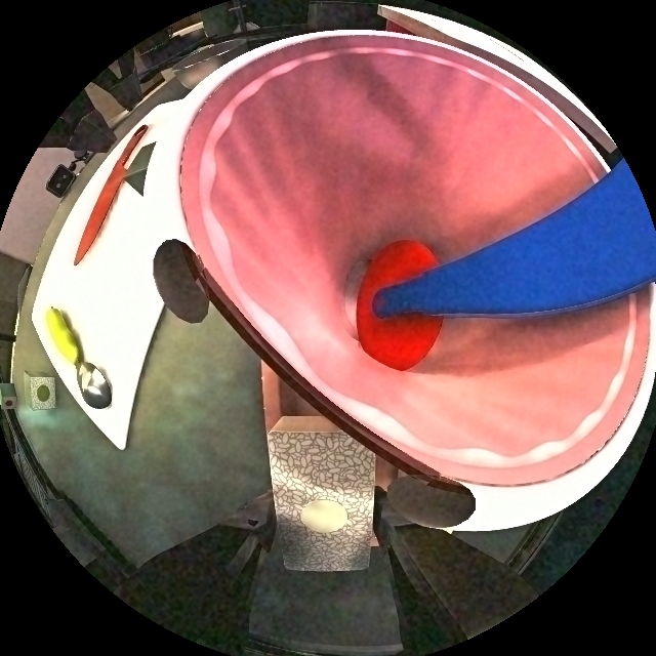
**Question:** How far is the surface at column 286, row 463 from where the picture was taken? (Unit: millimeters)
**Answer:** 69

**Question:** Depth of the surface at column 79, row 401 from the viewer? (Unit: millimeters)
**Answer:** 116

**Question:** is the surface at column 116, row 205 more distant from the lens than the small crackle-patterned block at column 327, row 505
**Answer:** yes

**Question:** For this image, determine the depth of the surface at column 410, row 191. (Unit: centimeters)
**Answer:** 8.5

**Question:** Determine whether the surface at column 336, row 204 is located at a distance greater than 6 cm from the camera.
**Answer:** yes

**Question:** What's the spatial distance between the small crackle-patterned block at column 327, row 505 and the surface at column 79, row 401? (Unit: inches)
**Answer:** 8.8

